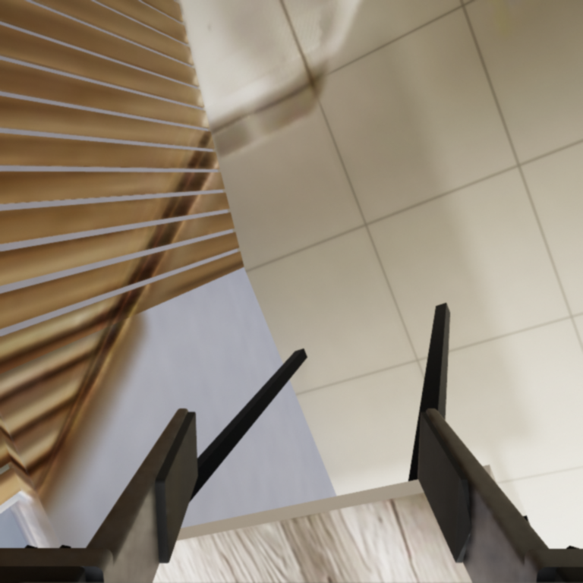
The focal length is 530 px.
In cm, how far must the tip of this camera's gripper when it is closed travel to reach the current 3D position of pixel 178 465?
5.6

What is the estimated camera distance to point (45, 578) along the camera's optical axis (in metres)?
0.110

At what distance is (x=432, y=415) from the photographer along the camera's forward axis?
201 millimetres

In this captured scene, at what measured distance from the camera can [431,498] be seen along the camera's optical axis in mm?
191

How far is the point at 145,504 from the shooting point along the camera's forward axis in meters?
0.147

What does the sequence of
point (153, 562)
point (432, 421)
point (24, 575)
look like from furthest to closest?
point (432, 421), point (153, 562), point (24, 575)

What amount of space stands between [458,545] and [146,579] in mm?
93

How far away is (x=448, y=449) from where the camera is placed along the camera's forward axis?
176 mm

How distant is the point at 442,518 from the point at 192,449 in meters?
0.093

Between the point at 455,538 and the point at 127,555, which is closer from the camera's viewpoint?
the point at 127,555

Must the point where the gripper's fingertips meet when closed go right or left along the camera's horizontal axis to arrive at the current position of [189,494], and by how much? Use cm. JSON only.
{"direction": "left", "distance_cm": 4.4}

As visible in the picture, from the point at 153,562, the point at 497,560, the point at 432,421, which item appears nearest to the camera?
the point at 497,560

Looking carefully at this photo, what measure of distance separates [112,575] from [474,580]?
0.331 ft

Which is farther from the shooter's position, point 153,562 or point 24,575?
point 153,562

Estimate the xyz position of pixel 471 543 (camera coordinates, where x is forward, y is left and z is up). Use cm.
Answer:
(15.6, -5.3, -7.5)

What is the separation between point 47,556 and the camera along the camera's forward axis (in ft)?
0.383

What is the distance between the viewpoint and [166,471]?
0.532 ft

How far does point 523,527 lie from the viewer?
13.3 centimetres

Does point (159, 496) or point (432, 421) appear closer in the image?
point (159, 496)

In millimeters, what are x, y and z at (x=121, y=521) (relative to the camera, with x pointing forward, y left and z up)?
(136, 44, -59)

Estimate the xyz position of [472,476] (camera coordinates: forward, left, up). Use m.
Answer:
(0.157, -0.054, -0.055)

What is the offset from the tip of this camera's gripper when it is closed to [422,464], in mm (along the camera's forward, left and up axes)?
(-6, -45, -6)

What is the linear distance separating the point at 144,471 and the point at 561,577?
0.370 ft

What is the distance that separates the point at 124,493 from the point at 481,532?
0.101m

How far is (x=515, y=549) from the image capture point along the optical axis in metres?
0.125

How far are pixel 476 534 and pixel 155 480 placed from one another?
0.311 ft
